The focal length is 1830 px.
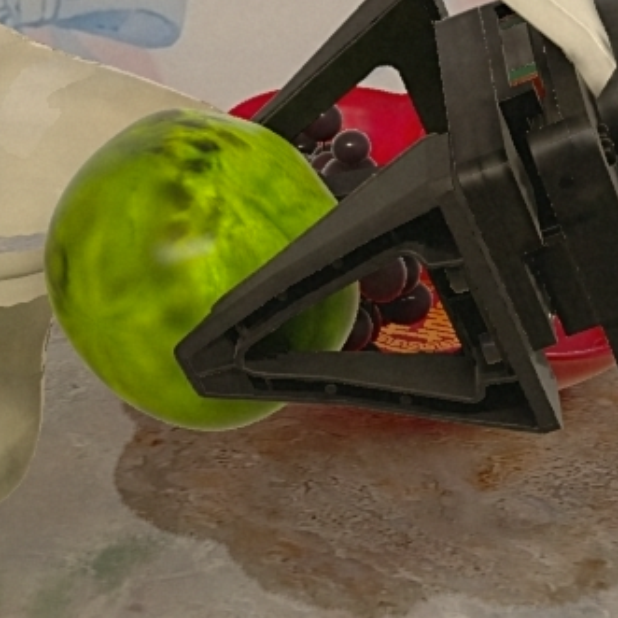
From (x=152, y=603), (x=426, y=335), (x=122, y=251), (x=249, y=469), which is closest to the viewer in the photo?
(x=122, y=251)

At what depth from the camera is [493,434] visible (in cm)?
65.3

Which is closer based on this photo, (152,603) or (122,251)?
(122,251)

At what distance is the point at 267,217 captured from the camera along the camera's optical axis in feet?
1.315

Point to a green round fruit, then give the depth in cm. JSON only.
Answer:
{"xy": [155, 191], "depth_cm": 39.5}

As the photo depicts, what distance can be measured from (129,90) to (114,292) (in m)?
0.080

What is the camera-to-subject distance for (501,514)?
0.609 m

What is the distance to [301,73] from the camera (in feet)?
1.443

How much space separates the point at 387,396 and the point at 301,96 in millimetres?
84

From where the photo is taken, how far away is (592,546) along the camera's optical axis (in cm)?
59.3

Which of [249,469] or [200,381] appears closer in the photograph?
[200,381]

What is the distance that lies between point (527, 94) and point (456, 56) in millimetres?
28

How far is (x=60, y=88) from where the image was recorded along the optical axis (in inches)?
18.27

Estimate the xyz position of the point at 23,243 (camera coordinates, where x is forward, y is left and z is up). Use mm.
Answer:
(786, 121, 28)

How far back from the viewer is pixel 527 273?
360mm

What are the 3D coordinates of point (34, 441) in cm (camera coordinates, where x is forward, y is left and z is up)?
(52.0, 7.7, -3.7)

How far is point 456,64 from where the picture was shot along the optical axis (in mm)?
383

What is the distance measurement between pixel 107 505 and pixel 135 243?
0.237 m
